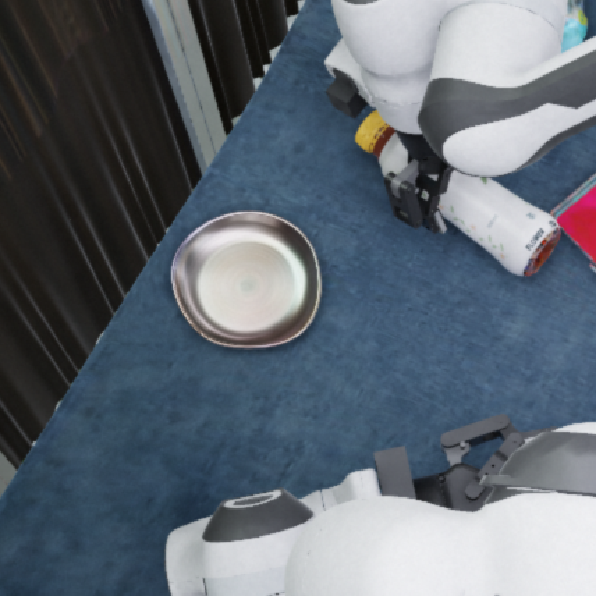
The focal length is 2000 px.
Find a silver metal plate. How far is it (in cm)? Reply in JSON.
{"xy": [219, 273], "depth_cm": 184.0}
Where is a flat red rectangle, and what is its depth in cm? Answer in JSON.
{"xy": [591, 231], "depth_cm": 183.8}
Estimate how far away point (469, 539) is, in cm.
119.7
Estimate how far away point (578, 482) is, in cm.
116.3
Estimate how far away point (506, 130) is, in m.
1.48
